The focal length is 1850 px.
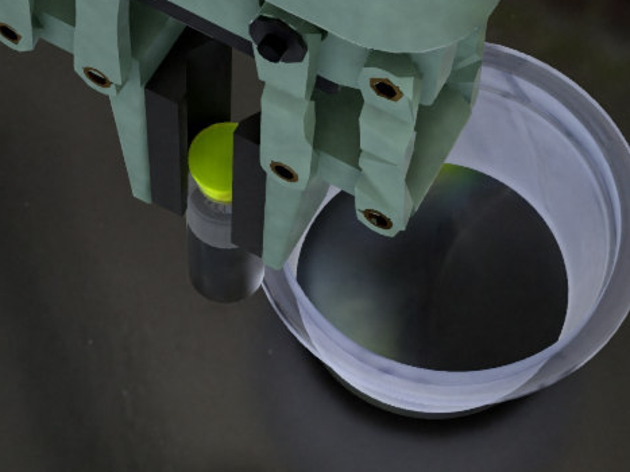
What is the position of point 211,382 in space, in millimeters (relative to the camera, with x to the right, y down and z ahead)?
(-29, 41, 516)

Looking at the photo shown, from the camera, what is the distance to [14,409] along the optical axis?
1.675ft

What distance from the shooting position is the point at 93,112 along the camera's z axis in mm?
550

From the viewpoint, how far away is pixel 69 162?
543 millimetres

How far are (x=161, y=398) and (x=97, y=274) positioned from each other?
0.138 ft

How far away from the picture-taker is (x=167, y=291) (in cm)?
52.7

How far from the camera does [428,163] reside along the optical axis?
0.34 metres

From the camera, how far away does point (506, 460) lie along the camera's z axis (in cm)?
50.9

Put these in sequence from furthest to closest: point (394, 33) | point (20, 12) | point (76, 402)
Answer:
1. point (76, 402)
2. point (20, 12)
3. point (394, 33)

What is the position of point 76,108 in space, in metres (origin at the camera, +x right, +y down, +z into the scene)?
(-0.071, -0.038, 0.551)

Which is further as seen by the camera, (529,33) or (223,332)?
(529,33)

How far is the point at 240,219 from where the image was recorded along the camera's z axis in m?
0.38

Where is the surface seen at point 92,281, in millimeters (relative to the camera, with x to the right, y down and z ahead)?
(-64, 13, 527)

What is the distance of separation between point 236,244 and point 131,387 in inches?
5.15

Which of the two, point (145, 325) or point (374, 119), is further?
point (145, 325)

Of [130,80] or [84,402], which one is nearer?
[130,80]

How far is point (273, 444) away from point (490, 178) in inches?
3.94

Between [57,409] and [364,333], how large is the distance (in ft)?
0.29

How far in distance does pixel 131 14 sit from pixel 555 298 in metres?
0.21

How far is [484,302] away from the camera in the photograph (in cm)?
51.8

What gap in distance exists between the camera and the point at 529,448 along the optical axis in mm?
511

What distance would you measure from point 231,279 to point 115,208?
4.97 inches

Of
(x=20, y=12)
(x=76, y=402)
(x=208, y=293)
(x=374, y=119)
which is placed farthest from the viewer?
(x=76, y=402)
